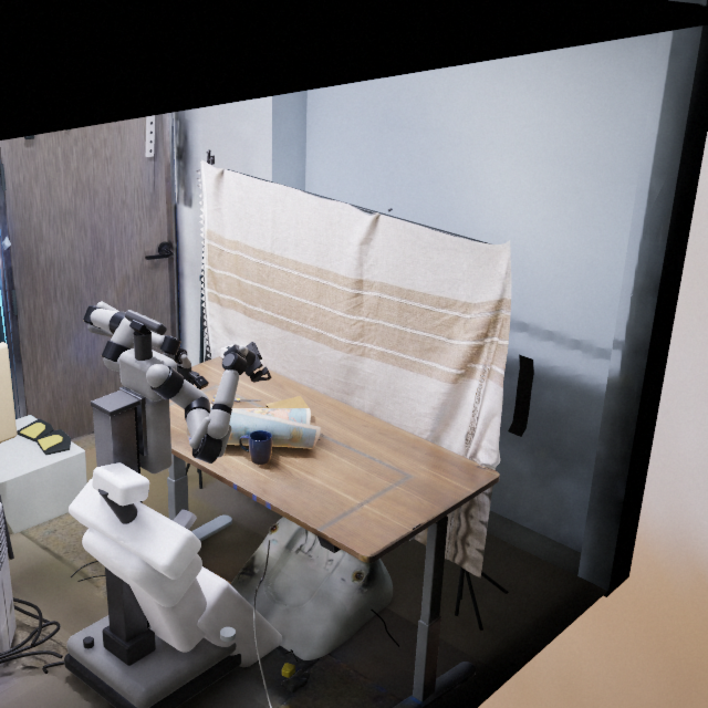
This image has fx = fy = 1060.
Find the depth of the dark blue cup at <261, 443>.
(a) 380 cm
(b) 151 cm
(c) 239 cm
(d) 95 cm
a
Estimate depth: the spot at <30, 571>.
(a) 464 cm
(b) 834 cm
a
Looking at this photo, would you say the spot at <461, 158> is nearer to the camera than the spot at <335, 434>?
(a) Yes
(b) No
b
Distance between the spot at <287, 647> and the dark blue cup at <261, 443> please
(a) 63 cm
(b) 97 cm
b
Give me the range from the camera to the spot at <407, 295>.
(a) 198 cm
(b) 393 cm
b
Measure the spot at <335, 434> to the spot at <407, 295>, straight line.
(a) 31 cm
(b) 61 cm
b
